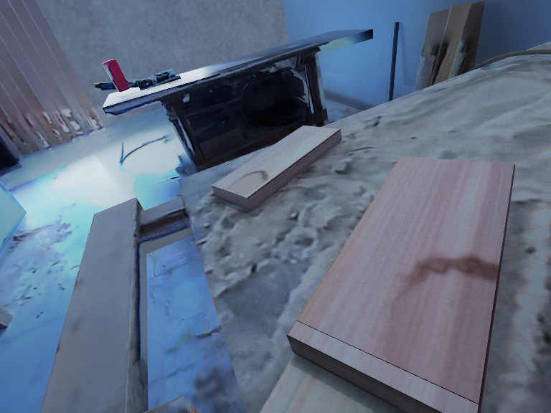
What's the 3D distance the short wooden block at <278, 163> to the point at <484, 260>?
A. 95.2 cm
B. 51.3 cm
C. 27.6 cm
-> C
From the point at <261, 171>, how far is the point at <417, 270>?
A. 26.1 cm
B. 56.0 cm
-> A
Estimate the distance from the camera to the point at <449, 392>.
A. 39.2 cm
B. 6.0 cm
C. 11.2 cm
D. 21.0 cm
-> C
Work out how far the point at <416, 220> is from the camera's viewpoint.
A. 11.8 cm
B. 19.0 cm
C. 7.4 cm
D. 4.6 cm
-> B
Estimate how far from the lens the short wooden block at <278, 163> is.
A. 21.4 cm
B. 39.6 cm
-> B
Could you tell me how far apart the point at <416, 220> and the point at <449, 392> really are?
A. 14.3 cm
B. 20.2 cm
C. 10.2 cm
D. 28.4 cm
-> C
